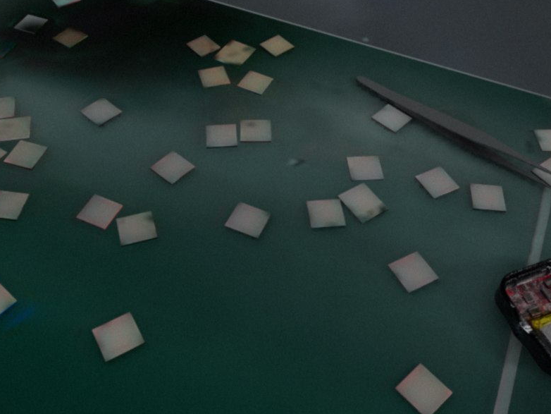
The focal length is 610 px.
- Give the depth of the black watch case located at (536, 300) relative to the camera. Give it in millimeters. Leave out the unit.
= 254
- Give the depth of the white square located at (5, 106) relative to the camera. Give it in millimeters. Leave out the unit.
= 321
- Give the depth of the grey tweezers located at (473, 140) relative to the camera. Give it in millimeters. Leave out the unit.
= 306
